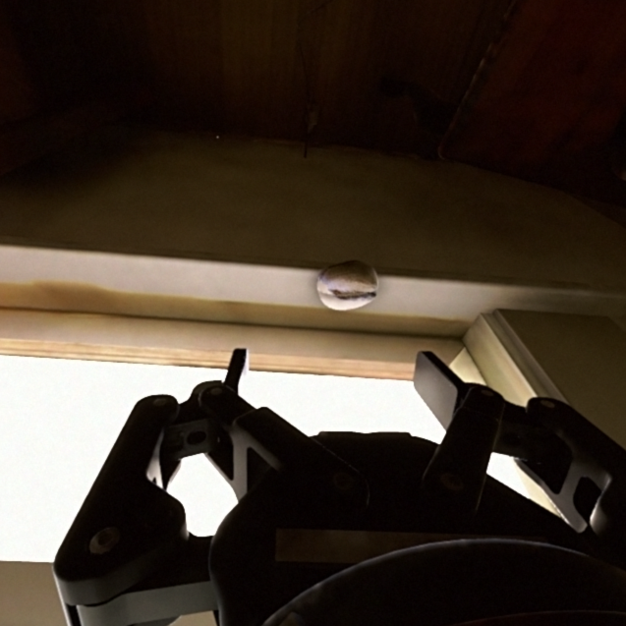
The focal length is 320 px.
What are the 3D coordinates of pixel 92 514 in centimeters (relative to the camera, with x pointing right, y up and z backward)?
(-4.8, -4.3, -6.5)

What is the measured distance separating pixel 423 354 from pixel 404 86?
73.6 centimetres

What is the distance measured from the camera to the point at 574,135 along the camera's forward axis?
426 millimetres

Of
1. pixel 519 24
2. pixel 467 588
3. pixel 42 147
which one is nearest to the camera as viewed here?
pixel 467 588

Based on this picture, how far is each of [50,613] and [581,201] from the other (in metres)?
1.073

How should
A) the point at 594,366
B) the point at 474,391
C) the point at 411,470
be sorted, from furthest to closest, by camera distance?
the point at 594,366
the point at 474,391
the point at 411,470

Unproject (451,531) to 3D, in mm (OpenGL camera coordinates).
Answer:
(29, -47, -72)

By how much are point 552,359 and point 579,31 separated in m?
0.350

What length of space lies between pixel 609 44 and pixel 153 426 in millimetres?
563

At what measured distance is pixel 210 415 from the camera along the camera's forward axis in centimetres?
10.4

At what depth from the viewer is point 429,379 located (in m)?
0.152

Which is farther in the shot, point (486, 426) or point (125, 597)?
point (486, 426)

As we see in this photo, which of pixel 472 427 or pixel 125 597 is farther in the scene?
pixel 472 427

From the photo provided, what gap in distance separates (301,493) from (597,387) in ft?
1.110

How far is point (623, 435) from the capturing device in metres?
0.267

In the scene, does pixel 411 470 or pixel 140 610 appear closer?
pixel 140 610

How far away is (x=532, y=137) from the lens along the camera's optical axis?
423 millimetres

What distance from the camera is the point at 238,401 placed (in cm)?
10.7

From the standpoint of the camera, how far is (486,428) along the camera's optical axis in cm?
9.7

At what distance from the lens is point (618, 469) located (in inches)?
3.59

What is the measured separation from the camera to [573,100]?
0.400 m

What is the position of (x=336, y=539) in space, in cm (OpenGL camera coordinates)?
(0.4, -4.6, -6.6)

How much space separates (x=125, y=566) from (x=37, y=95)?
2.002 feet
